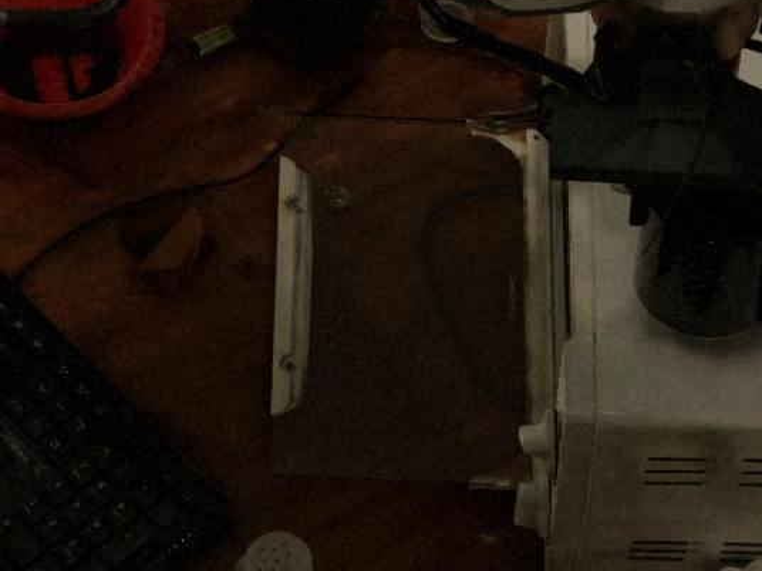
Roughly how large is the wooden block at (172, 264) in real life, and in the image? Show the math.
True size ≈ 5.0 cm
Edge pixels: (153, 288), (203, 229)
Size in pixels = sqrt((203 - 153)^2 + (288 - 229)^2) = 77 px
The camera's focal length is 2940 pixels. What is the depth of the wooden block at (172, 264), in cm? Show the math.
Distance from the camera = focal length * true size / size in pixels = 2940 * 5.0 / 77 = 190.9 cm
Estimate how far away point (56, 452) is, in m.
1.832
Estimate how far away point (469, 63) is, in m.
2.056
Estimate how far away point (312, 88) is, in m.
2.038
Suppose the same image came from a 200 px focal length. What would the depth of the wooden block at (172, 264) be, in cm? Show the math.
Distance from the camera = focal length * true size / size in pixels = 200 * 5.0 / 77 = 13.0 cm
